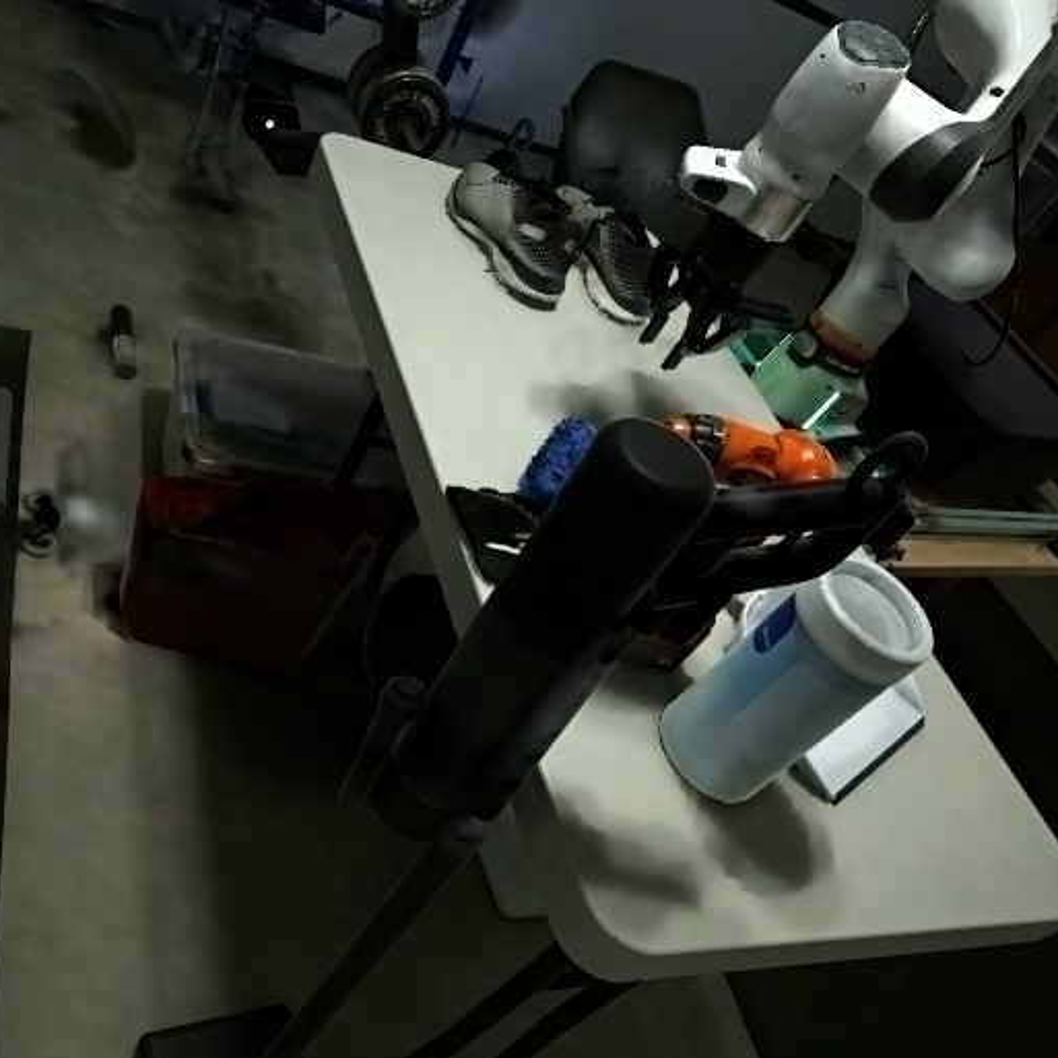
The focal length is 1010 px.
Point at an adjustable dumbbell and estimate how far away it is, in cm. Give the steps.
Pixel: (409, 112)
Opposite edges: (346, 82), (451, 113)
Size in the image = √((451 − 346)² + (113 − 82)²) = 109 px
Actual size ≈ 19.9 cm
Distance from the camera = focal length × actual size ÷ size in the image = 1010 × 19.9 ÷ 109 = 184.4 cm
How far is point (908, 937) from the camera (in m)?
0.868
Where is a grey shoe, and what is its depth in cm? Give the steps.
Pixel: (539, 262)
Opposite edges: (490, 252), (558, 197)
Size in the image = √((558 − 490)² + (252 − 197)²) = 87 px
Actual size ≈ 11.6 cm
Distance from the camera = focal length × actual size ÷ size in the image = 1010 × 11.6 ÷ 87 = 134.7 cm
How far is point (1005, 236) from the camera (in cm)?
135.2
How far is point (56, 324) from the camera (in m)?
2.319
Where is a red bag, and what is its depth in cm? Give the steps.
Pixel: (271, 601)
Opposite edges: (132, 539), (348, 592)
Size in the image = √((348 − 132)² + (592 − 539)²) = 222 px
Actual size ≈ 37.4 cm
Distance from the camera = focal length × actual size ÷ size in the image = 1010 × 37.4 ÷ 222 = 170.2 cm
